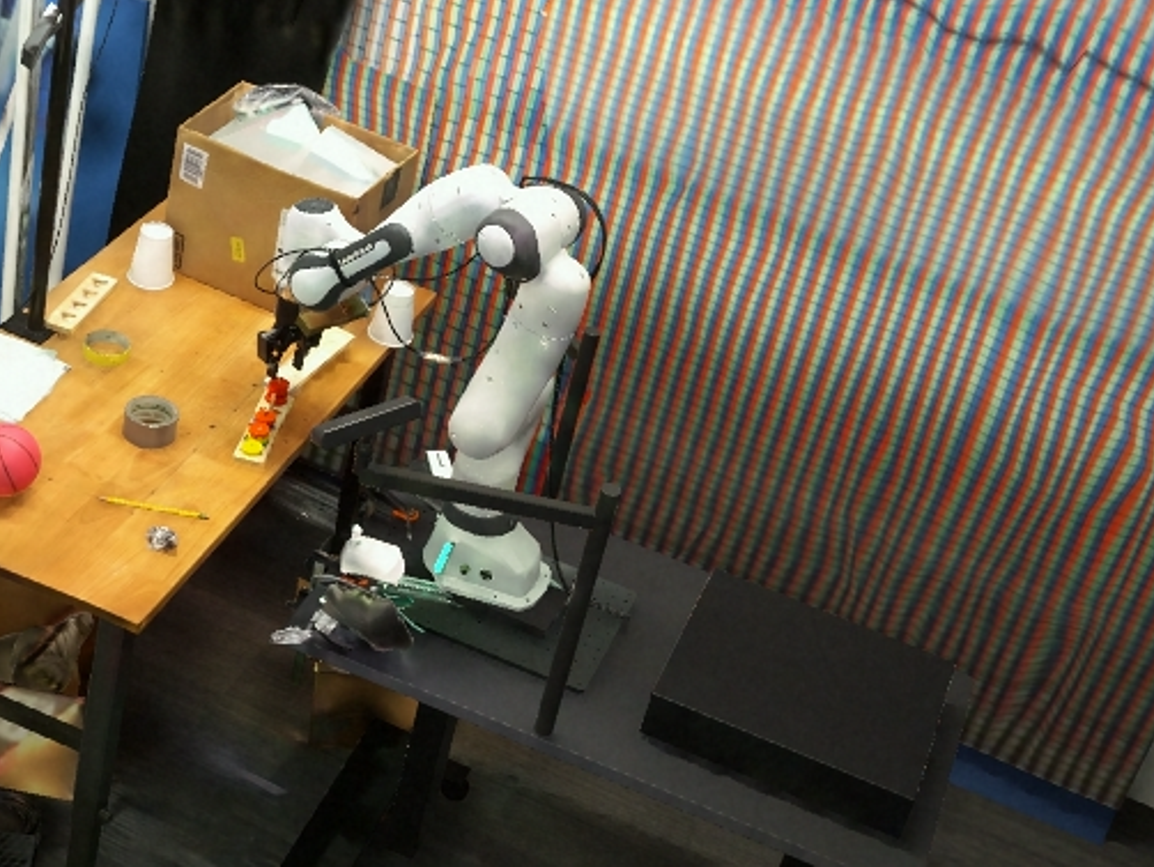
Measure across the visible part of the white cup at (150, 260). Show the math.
True size ≈ 12.7 cm
Endpoints: (150, 223), (150, 289)
Size in the image = 289 - 223 = 66 px
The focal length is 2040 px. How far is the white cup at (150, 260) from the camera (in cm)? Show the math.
Distance = focal length · true size / size in the image = 2040 · 12.7 / 66 = 392.5 cm
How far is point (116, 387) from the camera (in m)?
3.608
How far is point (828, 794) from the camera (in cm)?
327.0
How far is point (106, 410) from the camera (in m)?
3.546
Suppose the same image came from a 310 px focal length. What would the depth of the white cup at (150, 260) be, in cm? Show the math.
Distance = focal length · true size / size in the image = 310 · 12.7 / 66 = 59.7 cm
